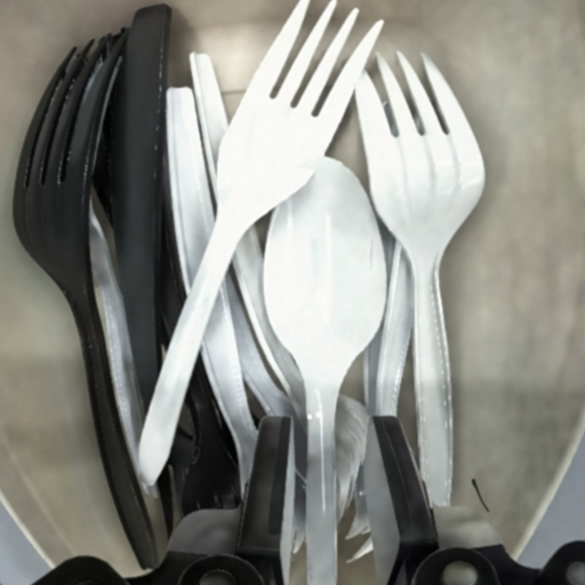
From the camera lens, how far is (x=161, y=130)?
0.234 ft

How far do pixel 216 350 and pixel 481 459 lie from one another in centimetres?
7.6

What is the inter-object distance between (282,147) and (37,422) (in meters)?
0.101

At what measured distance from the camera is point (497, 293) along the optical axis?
7.3 centimetres

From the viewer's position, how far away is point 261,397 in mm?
97

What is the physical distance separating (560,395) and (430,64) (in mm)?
82

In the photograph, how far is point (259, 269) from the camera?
0.094m

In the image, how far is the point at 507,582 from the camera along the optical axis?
0.114 feet

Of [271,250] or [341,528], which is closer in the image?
[271,250]

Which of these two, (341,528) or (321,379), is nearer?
(321,379)

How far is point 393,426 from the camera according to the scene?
0.071 metres

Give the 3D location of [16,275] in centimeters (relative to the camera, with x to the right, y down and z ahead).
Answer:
(-7.3, -0.6, 7.7)

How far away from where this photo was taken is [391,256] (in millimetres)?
89

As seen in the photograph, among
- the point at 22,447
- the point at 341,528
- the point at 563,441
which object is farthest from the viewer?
the point at 341,528

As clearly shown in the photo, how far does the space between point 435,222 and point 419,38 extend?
0.049m

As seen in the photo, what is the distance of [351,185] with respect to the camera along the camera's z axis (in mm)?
82

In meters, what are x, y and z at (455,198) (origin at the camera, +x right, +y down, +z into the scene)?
(0.034, -0.021, 0.071)
